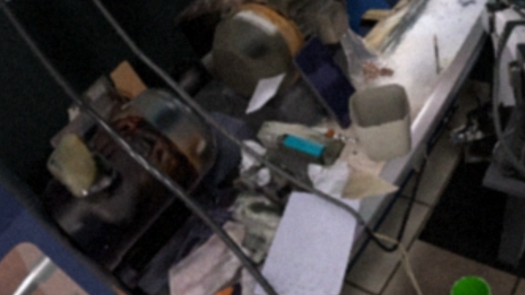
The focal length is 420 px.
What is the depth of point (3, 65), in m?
0.745
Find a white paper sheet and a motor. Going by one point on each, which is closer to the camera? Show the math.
White paper sheet: pixel (308, 272), depth ≈ 56.3 cm
Motor: pixel (90, 183), depth ≈ 48.7 cm
Compare the depths: 48.7 < 56.3
Closer to the camera: motor
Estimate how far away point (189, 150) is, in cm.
58.6
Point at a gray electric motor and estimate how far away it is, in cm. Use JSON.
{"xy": [254, 57], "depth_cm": 68.7}
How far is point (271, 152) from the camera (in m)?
0.730
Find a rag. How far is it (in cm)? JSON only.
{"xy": [202, 268], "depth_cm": 58.5}
